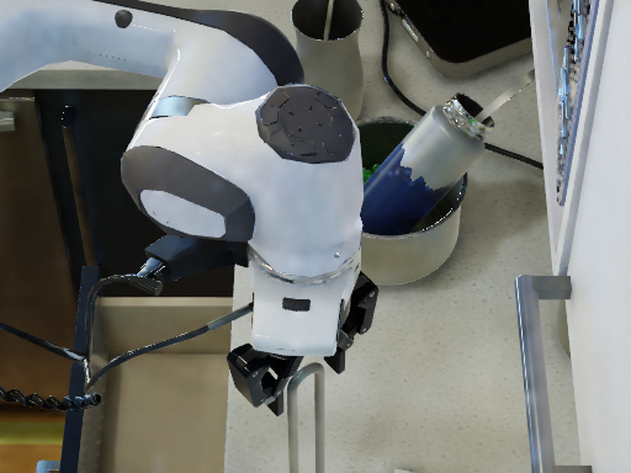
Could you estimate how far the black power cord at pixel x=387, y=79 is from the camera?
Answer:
2.08 m
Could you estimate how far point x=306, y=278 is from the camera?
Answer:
1.28 m
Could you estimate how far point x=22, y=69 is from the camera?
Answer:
1.34 m
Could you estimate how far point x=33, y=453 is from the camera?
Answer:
2.83 m
